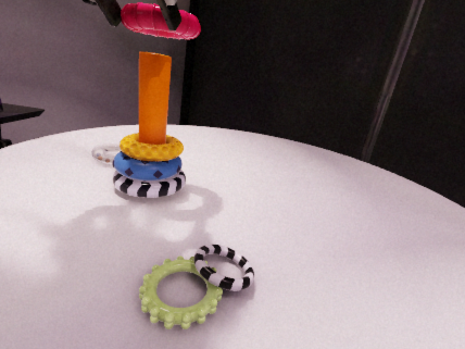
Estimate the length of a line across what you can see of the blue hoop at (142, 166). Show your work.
Physical size ≈ 9.1 cm
Opposite edges: (112, 164), (180, 169)
Apparent size = sqrt((180 - 112)^2 + (169 - 164)^2) = 68 px
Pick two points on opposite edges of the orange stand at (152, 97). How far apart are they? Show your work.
Physical size ≈ 3.7 cm
Opposite edges: (139, 97), (168, 97)
Apparent size = 168 - 139 = 29 px
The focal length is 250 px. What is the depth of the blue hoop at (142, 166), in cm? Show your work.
Distance = focal length * physical size / apparent size = 250 * 9.1 / 68 = 33.5 cm
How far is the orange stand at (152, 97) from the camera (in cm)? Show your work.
Distance = focal length * physical size / apparent size = 250 * 3.7 / 29 = 31.9 cm
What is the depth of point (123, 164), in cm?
32.8
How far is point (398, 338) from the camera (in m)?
0.203
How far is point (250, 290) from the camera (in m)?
0.225
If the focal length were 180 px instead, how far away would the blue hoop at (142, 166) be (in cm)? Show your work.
Distance = focal length * physical size / apparent size = 180 * 9.1 / 68 = 24.1 cm
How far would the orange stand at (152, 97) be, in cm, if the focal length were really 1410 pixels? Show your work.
Distance = focal length * physical size / apparent size = 1410 * 3.7 / 29 = 179.9 cm
